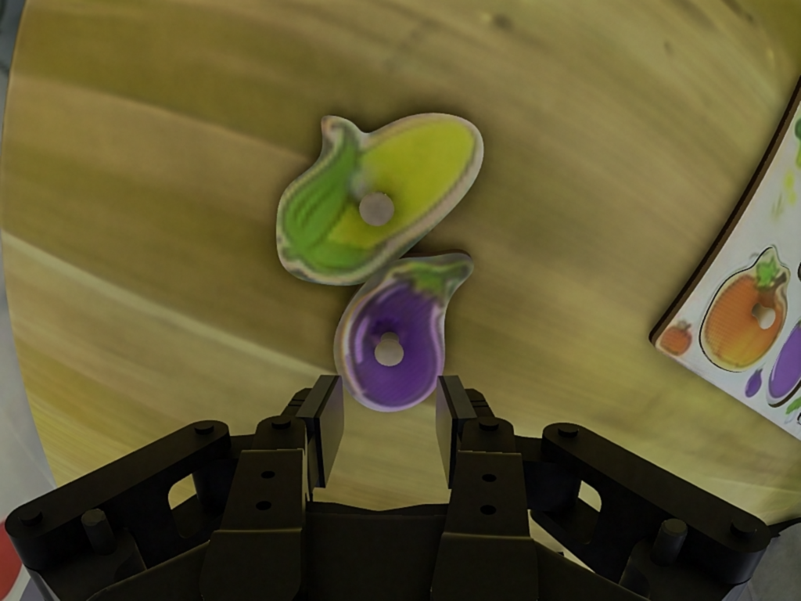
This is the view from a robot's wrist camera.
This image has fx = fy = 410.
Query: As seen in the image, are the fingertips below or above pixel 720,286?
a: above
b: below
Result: b
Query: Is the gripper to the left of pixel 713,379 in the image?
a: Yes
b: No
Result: a
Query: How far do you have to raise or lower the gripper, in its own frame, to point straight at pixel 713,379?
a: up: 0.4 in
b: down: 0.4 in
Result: b
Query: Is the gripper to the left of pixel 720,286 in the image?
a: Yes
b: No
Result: a
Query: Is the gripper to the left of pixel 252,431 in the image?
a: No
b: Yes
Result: a
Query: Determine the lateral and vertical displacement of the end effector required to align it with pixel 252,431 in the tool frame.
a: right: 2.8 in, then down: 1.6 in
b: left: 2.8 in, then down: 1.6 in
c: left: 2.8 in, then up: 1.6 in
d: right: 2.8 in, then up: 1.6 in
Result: b
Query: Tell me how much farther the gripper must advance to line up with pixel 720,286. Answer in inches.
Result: 0.7 in.
